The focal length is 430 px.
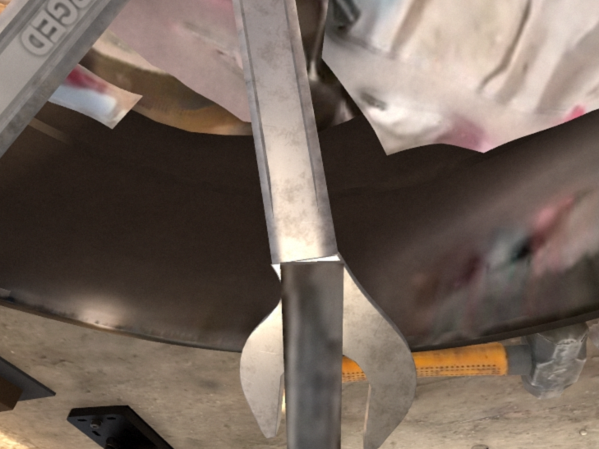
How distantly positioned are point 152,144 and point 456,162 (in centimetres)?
12.8

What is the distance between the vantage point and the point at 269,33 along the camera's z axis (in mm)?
126

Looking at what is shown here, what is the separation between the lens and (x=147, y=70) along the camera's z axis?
18.6cm

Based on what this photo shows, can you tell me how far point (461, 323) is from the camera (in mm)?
130

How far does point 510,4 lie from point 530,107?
3.4 cm

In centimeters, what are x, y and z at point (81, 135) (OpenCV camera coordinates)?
(-8.6, -3.5, 17.8)

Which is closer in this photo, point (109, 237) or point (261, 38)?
point (261, 38)

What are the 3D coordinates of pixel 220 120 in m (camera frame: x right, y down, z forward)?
(-0.034, -0.046, 0.196)

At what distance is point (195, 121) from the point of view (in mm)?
193

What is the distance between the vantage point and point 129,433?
0.50m

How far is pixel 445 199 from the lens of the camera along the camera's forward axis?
163 millimetres

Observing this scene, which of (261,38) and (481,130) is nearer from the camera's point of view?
(261,38)

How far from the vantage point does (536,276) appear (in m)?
0.13

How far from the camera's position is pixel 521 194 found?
0.481 ft

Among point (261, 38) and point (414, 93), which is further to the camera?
point (414, 93)

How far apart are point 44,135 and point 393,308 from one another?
0.474ft

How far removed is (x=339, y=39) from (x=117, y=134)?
99 millimetres

